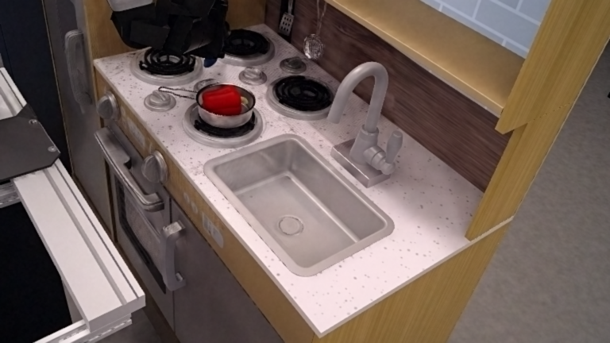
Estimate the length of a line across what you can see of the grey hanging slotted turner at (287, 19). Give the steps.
Real span ≈ 5.6 cm
Edges: (283, 33), (292, 6)
Apparent span = √((292 − 283)² + (33 − 6)²) = 28 px
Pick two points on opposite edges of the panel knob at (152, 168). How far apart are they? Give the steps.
Real span ≈ 5.0 cm
Edges: (149, 154), (156, 183)
Apparent span = √((156 − 149)² + (183 − 154)²) = 30 px
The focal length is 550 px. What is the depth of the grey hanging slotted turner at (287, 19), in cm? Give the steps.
Depth = focal length × real span / apparent span = 550 × 5.6 / 28 = 110.0 cm
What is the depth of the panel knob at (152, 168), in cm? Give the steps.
Depth = focal length × real span / apparent span = 550 × 5.0 / 30 = 91.7 cm
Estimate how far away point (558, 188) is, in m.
1.920
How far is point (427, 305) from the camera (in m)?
0.852
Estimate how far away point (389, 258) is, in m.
0.750
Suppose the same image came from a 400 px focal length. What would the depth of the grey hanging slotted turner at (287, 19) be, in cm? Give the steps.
Depth = focal length × real span / apparent span = 400 × 5.6 / 28 = 80.0 cm
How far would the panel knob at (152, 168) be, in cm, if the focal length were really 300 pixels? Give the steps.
Depth = focal length × real span / apparent span = 300 × 5.0 / 30 = 50.0 cm
